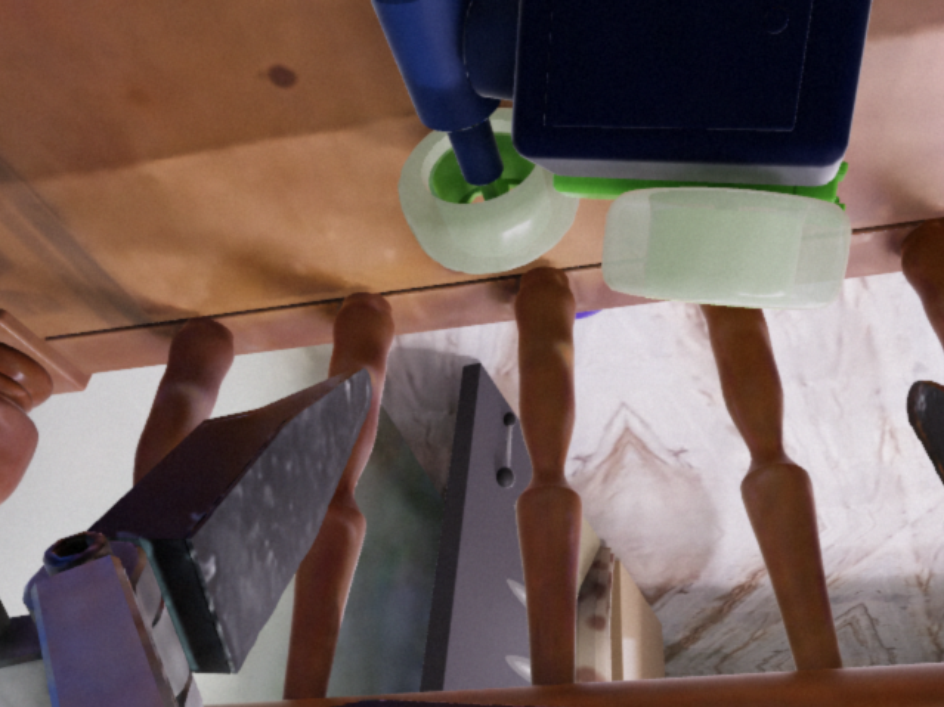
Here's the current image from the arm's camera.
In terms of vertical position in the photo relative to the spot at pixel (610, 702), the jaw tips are further up.
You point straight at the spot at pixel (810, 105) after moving 4.8 cm to the right and 4.2 cm up.
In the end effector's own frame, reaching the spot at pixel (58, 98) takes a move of 23.3 cm to the left, 3.8 cm up and 18.0 cm forward.
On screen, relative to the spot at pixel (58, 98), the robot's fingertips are lower.
